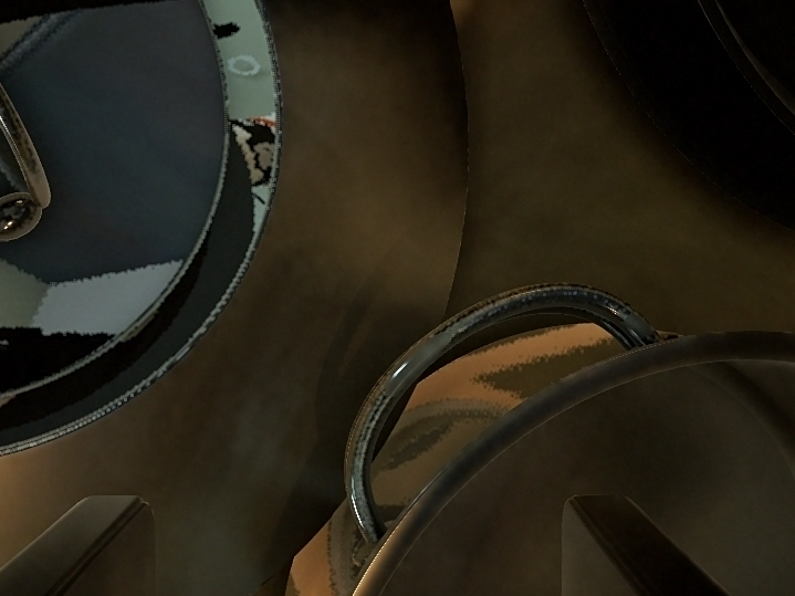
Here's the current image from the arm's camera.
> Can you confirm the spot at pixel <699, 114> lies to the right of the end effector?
yep
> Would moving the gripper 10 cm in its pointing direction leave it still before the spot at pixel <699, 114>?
yep
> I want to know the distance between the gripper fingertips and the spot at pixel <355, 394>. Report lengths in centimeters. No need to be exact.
14
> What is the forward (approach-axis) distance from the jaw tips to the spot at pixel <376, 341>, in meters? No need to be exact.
0.14
